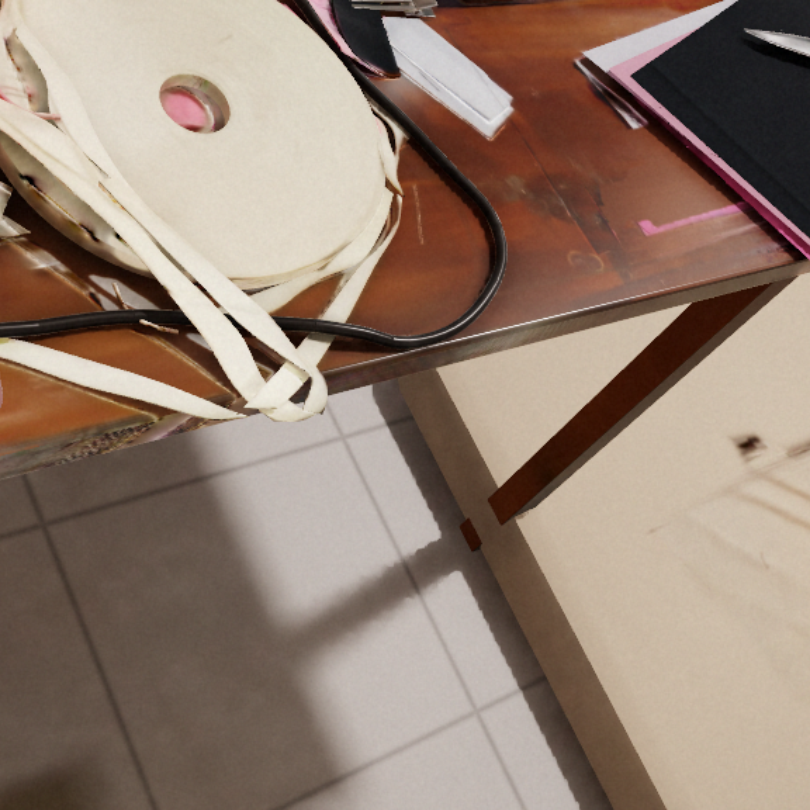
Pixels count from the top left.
What left-right shift would put the TCP in line with the cream tape roll at pixel (296, 100) (centimetres)? Count left as positive. 7.3
move needed by the fingertips to reach the black cord at pixel (497, 272), gripper frame
Measure in centimetres. Count left and down and forward as positive. (-1.8, 13.9, 39.8)
Find the depth of the cream tape roll at pixel (296, 100). Measure in centimetres. 51.5
